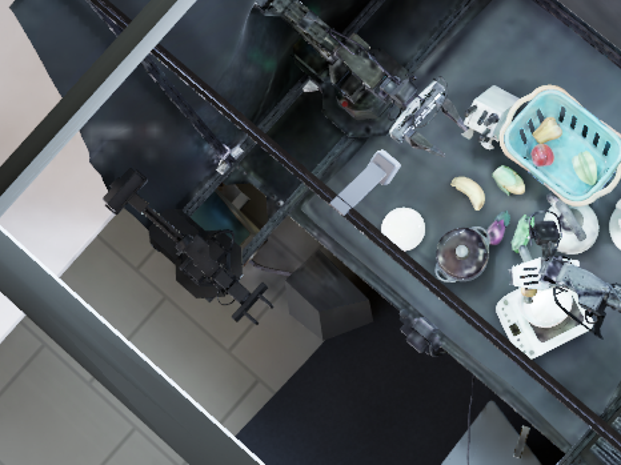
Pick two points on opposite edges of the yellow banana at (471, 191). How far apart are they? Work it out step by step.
Physical size ≈ 8.5 cm
Edges: (457, 177), (483, 203)
Size in pixels = √((483 - 457)² + (203 - 177)²) = 37 px
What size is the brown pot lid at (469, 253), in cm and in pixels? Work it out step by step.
Physical size ≈ 11.7 cm
Edges: (436, 253), (489, 253)
Size in pixels = 489 - 436 = 53 px
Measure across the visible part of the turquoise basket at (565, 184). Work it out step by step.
Physical size ≈ 28.8 cm
Edges: (513, 105), (615, 186)
Size in pixels = √((615 - 513)² + (186 - 105)²) = 130 px
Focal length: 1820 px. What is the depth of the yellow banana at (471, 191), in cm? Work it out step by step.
Depth = focal length × physical size / size in pixels = 1820 × 8.5 / 37 = 418.1 cm
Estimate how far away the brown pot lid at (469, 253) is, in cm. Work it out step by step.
Depth = focal length × physical size / size in pixels = 1820 × 11.7 / 53 = 401.8 cm
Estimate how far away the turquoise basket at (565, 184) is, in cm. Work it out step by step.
Depth = focal length × physical size / size in pixels = 1820 × 28.8 / 130 = 403.2 cm
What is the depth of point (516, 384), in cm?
400.7
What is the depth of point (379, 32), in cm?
421.2
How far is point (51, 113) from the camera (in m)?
2.019
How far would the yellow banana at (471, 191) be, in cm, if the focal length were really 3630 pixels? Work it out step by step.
Depth = focal length × physical size / size in pixels = 3630 × 8.5 / 37 = 833.9 cm
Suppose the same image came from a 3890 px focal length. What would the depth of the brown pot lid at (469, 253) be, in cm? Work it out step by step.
Depth = focal length × physical size / size in pixels = 3890 × 11.7 / 53 = 858.7 cm
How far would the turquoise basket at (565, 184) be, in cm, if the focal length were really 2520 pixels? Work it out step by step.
Depth = focal length × physical size / size in pixels = 2520 × 28.8 / 130 = 558.3 cm
